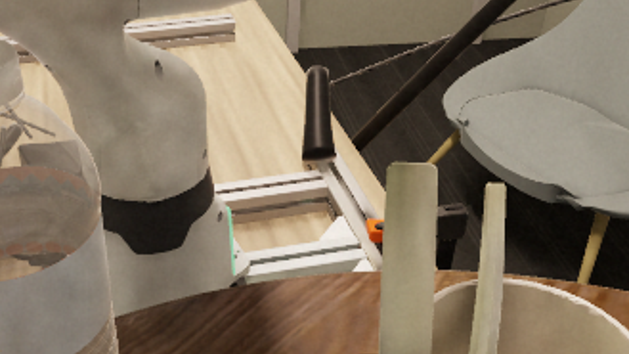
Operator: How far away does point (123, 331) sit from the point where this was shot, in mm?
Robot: 384 mm.
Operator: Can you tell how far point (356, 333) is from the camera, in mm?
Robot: 395 mm.
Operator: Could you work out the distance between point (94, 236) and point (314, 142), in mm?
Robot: 661 mm.
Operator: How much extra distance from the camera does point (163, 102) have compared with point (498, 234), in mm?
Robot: 283 mm.
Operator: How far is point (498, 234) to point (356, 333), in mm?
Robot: 141 mm.
